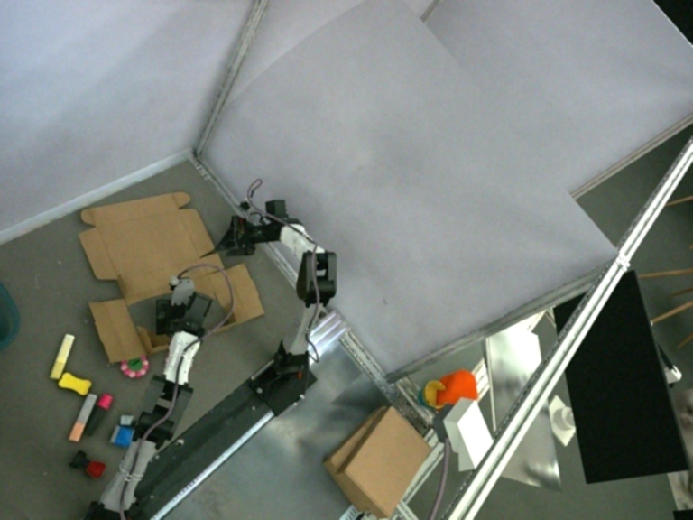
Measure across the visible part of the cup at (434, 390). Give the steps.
Real size ≈ 8.8 cm
Endpoints: (434, 380), (434, 407)
Apparent size = 407 - 380 = 27 px
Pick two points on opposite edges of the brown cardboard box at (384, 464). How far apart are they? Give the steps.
Real size ≈ 26.8 cm
Endpoints: (359, 499), (412, 427)
Apparent size = √((412 - 359)² + (499 - 427)²) = 89 px
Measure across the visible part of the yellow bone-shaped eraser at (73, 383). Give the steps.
Real size ≈ 7.0 cm
Endpoints: (61, 379), (88, 389)
Apparent size = √((88 - 61)² + (389 - 379)²) = 29 px
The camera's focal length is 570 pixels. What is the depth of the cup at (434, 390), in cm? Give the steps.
Distance from the camera = focal length · real size / apparent size = 570 · 8.8 / 27 = 185.8 cm
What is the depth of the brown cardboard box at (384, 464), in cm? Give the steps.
Distance from the camera = focal length · real size / apparent size = 570 · 26.8 / 89 = 171.6 cm
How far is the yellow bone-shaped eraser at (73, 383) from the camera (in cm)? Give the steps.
Distance from the camera = focal length · real size / apparent size = 570 · 7.0 / 29 = 137.6 cm
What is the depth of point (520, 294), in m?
1.414
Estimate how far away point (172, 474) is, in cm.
148.0
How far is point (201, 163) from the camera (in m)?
1.987
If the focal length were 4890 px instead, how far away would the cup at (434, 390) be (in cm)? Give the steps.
Distance from the camera = focal length · real size / apparent size = 4890 · 8.8 / 27 = 1593.8 cm
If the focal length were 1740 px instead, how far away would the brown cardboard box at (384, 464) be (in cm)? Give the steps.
Distance from the camera = focal length · real size / apparent size = 1740 · 26.8 / 89 = 524.0 cm
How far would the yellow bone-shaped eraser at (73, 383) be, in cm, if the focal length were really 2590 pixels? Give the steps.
Distance from the camera = focal length · real size / apparent size = 2590 · 7.0 / 29 = 625.2 cm
